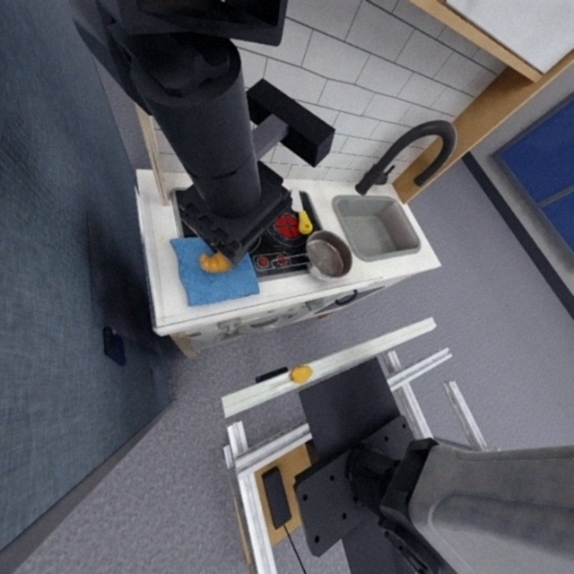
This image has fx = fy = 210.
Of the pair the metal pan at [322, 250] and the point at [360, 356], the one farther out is the metal pan at [322, 250].
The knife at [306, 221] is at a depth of 0.412 m.
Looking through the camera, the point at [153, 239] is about 0.317 m away.
